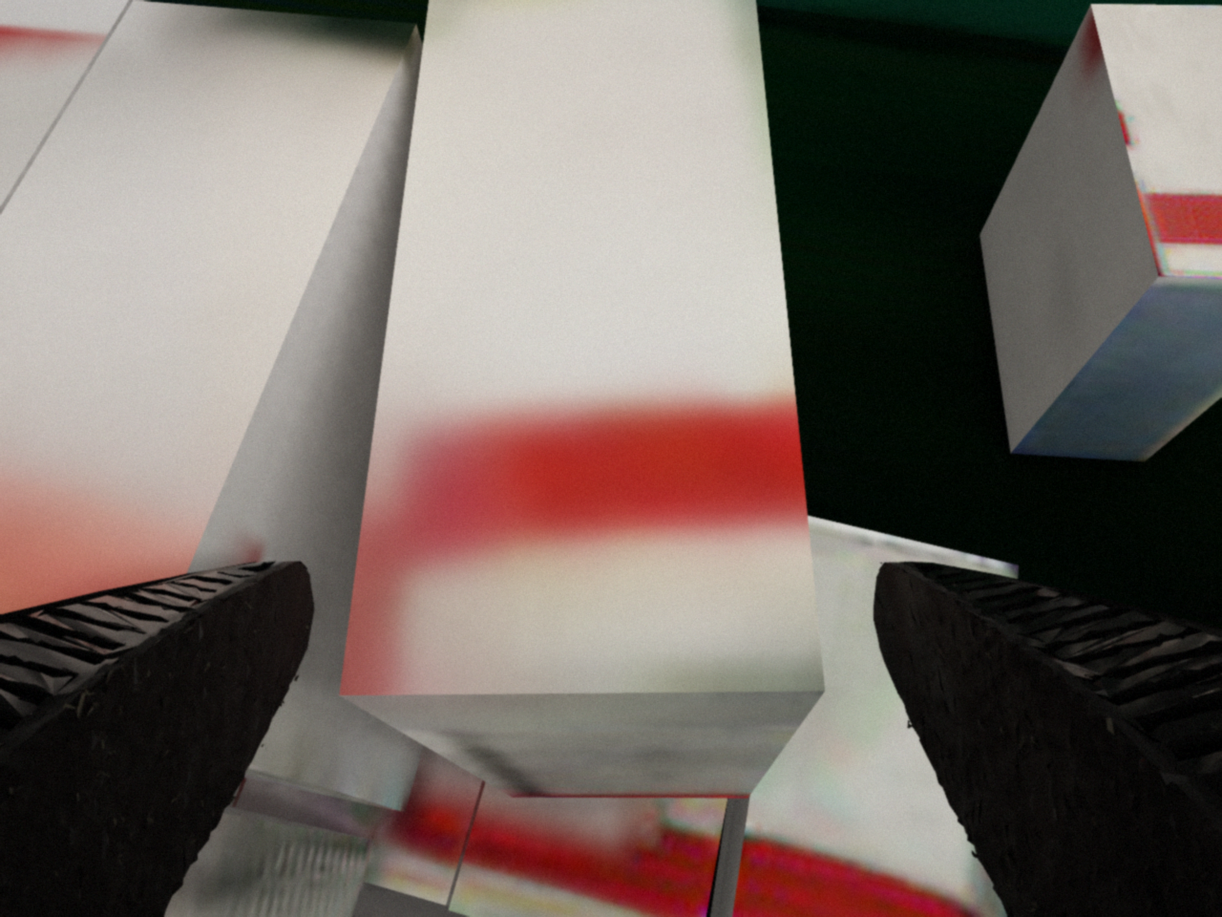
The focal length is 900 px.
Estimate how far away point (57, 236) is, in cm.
15.1
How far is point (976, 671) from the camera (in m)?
0.09
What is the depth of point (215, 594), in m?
0.09
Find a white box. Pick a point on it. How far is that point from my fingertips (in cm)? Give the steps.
Where the fingertips would meet: pixel (594, 567), depth ≈ 12.6 cm
White box: pixel (552, 157), depth ≈ 15.0 cm
Ahead = object depth − fingertip depth = 15.0 − 12.6 = 2.4 cm
Right of the fingertips ≈ -0.8 cm
Down from the fingertips ≈ -6.5 cm
Straight-line distance = √(ahead² + right² + down²) = √(2.4² + (-0.8)² + (-6.5)²) = 7.0 cm
